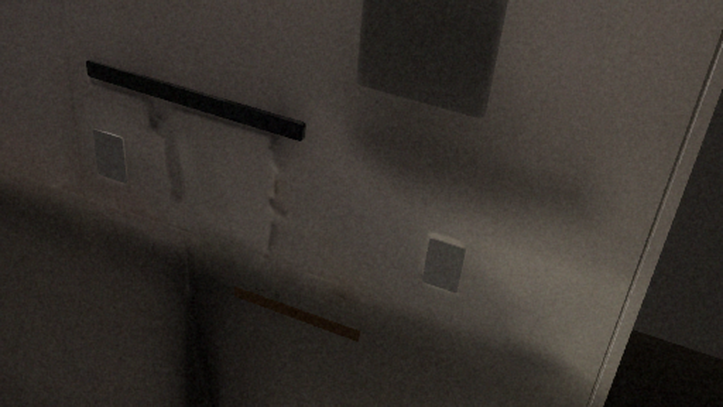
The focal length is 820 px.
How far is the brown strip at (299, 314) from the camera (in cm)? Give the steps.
Real size ≈ 31.8 cm
Opposite edges: (234, 291), (358, 336)
Apparent size = sqrt((358 - 234)^2 + (336 - 291)^2) = 132 px
Depth = focal length * real size / apparent size = 820 * 31.8 / 132 = 197.5 cm
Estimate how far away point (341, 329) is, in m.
1.842
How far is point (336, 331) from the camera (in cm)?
185.0
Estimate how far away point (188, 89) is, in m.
1.663
